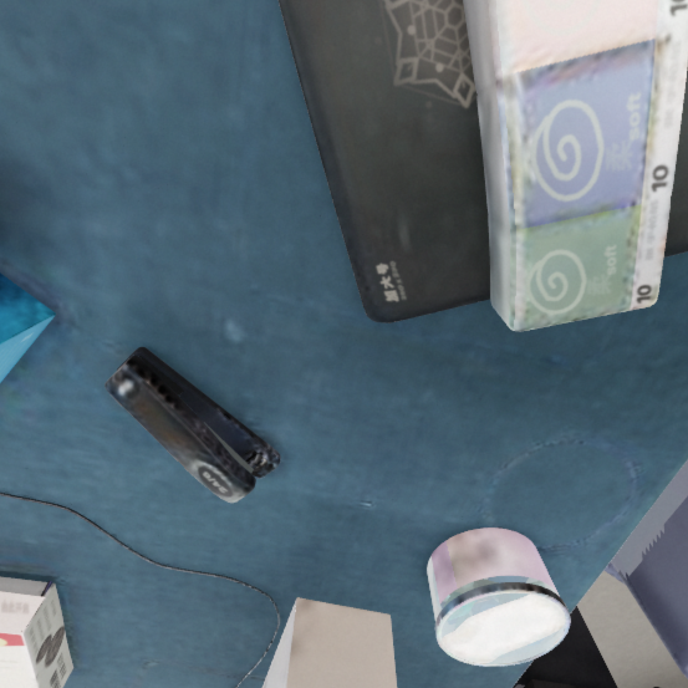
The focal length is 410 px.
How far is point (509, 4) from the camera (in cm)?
14.8
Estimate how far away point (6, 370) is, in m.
0.263
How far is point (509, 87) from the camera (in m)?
0.160
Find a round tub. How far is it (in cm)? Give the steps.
Pixel: (455, 561)
Endpoints: (428, 580), (541, 557)
Apparent span = sqrt((541 - 428)^2 + (580 - 557)^2) = 115 px
Physical span: about 9.5 cm
Distance from the camera = focal length * physical span / apparent span = 410 * 9.5 / 115 = 33.9 cm
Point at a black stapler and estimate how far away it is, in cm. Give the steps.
Pixel: (147, 391)
Endpoints: (117, 369), (256, 480)
Apparent span = sqrt((256 - 117)^2 + (480 - 369)^2) = 178 px
Physical span: about 11.0 cm
Distance from the camera = focal length * physical span / apparent span = 410 * 11.0 / 178 = 25.3 cm
